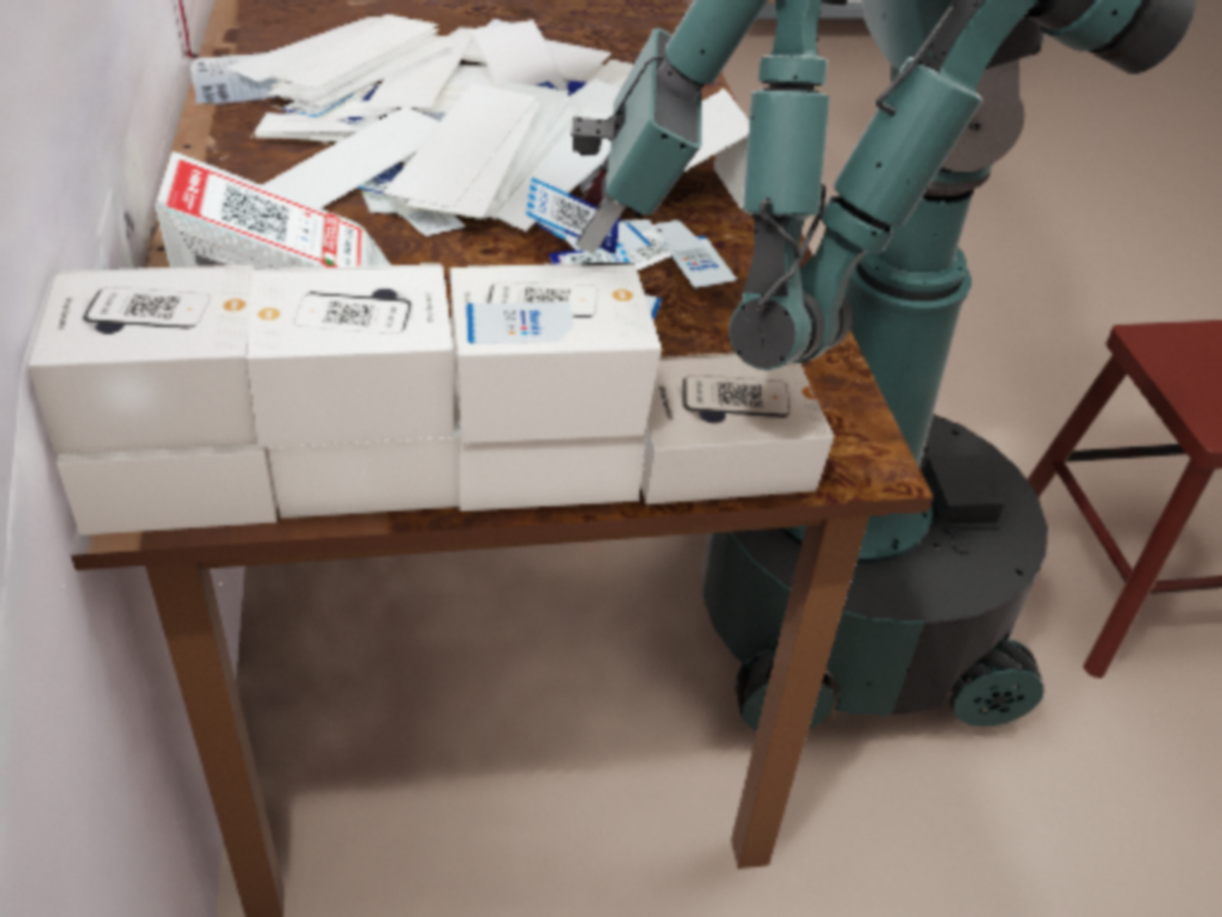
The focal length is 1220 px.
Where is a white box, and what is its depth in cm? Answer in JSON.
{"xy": [89, 359], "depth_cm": 93.2}
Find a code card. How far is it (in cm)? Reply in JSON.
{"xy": [552, 206], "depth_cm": 105.4}
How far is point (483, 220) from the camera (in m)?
1.445
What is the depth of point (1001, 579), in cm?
172.4
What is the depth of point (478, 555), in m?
2.067
